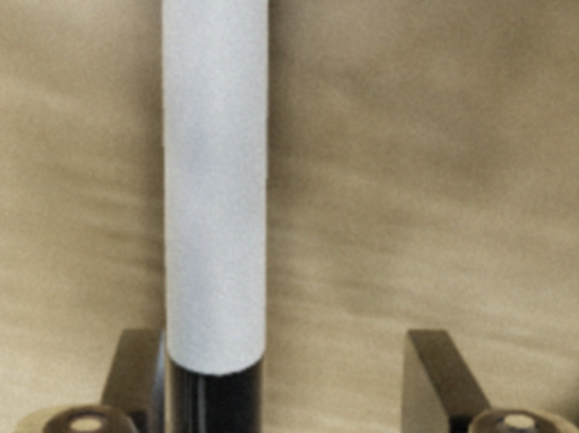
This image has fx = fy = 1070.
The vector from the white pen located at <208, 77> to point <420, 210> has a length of 5.4 cm.
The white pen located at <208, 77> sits 16.5 cm from the camera.
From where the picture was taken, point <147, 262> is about 19.9 cm away.
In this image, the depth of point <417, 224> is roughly 20.0 cm.
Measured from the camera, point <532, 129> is 19.3 cm away.
